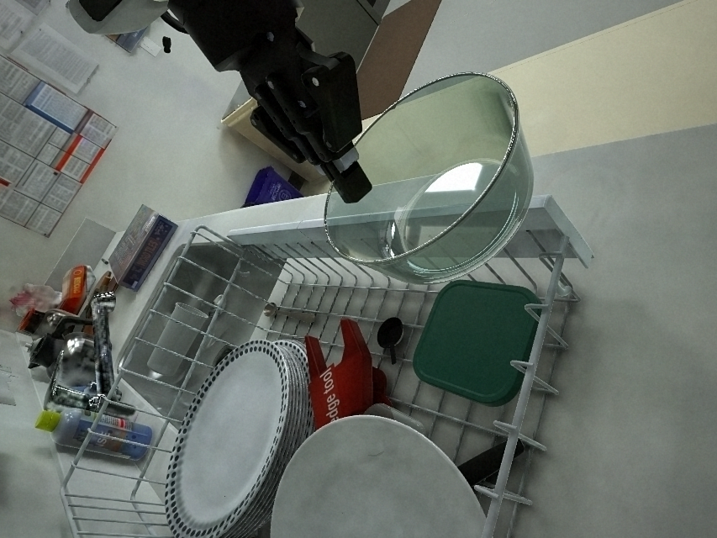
| the white plate seen at (218, 459) distance from viewpoint | 59.8 centimetres |
| the puzzle box seen at (144, 258) depth (from camera) | 150.0 centimetres |
| foreground pick, the clear bowl seen at (451, 152) vs point (708, 60) | the clear bowl seen at (451, 152) |
| the white wire dish rack seen at (543, 215) depth | 33.5 centimetres |
